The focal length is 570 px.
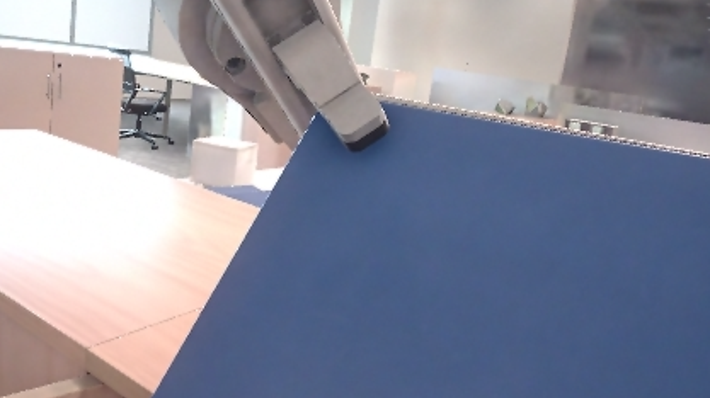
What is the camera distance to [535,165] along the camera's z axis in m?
0.178

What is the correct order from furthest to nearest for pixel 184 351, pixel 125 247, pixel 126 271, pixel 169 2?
pixel 125 247 > pixel 126 271 > pixel 169 2 > pixel 184 351

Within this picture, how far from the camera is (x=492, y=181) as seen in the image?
18.0 cm

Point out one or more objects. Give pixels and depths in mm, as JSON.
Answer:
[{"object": "white box", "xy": [229, 160], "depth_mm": 1563}]

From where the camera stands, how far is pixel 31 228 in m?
0.699

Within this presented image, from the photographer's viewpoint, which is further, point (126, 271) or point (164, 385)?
point (126, 271)

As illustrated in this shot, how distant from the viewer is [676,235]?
154 mm

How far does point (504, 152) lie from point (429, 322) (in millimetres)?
61

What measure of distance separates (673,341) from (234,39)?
0.216 m

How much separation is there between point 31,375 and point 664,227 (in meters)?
0.545

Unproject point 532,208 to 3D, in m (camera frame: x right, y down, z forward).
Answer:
(0.054, 0.003, 0.171)

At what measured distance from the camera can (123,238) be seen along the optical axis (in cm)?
70.5

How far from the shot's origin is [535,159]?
180mm

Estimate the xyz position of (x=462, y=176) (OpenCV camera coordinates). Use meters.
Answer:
(0.035, -0.008, 0.185)

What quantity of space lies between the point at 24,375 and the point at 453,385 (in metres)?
0.510

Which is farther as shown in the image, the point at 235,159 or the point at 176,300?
the point at 235,159

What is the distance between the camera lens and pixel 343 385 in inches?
6.38

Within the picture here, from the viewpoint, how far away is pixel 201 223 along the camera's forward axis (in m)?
0.800
